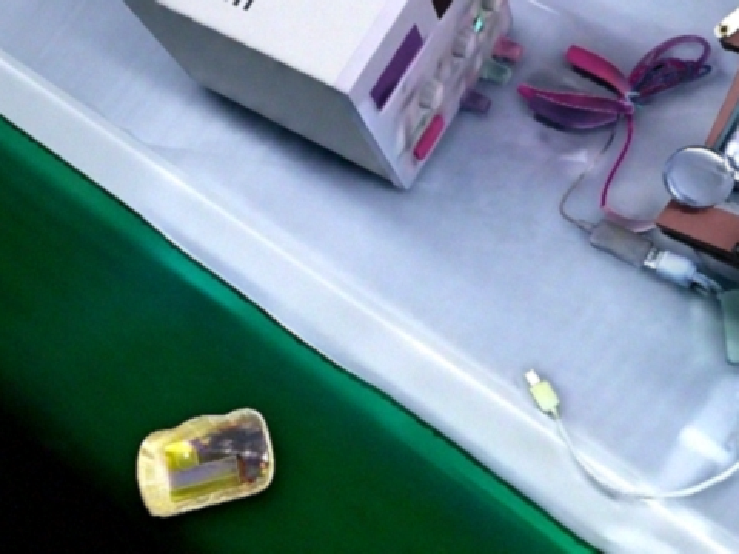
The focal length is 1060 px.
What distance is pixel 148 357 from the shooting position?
0.76 metres

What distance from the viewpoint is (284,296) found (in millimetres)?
732

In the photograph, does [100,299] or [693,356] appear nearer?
[693,356]

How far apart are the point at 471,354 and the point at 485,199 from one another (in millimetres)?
108

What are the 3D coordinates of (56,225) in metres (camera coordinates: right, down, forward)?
(-0.245, -0.040, 0.817)

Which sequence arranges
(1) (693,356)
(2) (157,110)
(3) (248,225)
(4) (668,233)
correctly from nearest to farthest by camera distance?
(4) (668,233), (1) (693,356), (3) (248,225), (2) (157,110)

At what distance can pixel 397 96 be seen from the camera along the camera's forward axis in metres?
0.65

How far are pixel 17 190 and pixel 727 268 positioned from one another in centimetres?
53.8

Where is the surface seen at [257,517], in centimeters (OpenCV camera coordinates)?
(-7.5, 16.1, 70.3)

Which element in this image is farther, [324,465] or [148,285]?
[148,285]

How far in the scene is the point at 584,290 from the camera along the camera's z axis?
0.68m

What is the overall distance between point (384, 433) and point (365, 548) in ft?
0.25

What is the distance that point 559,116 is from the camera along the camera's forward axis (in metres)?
0.70

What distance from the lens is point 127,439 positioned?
29.35 inches

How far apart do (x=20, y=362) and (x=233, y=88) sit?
0.861 feet

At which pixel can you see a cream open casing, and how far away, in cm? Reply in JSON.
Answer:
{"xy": [247, 463], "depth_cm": 69.8}

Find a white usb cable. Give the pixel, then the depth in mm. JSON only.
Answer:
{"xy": [550, 399], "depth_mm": 658}

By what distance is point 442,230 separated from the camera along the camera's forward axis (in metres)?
0.72

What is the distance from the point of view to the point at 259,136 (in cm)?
77.9
